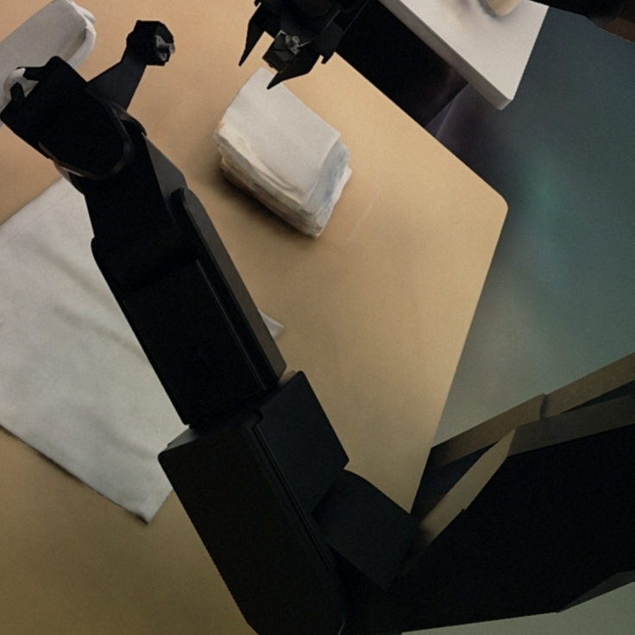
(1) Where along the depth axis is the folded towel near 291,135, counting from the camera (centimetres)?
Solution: The folded towel near 291,135 sits about 93.9 centimeters away.
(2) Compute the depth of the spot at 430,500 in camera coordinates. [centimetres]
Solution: Around 85.3 centimeters.
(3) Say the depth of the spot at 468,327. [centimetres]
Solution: Around 105.7 centimeters.
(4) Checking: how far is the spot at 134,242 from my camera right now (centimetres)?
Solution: Close to 47.0 centimeters.
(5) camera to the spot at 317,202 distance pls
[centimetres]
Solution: About 92.5 centimeters.
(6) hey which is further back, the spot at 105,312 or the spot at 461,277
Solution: Probably the spot at 461,277.
